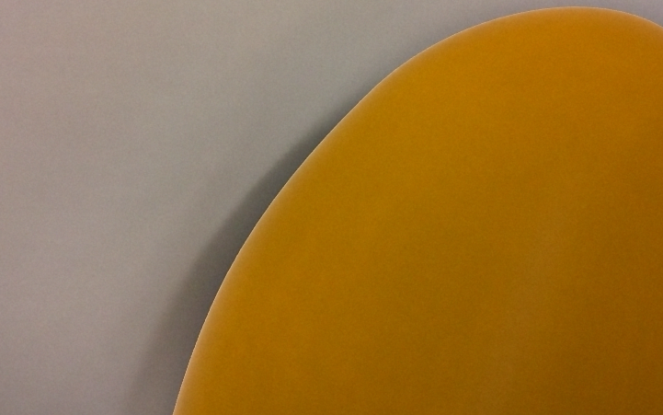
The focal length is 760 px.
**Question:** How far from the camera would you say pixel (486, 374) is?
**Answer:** 2.8 inches.

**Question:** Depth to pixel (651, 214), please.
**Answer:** 3.0 inches.

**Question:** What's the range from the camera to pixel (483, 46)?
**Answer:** 3.3 inches.

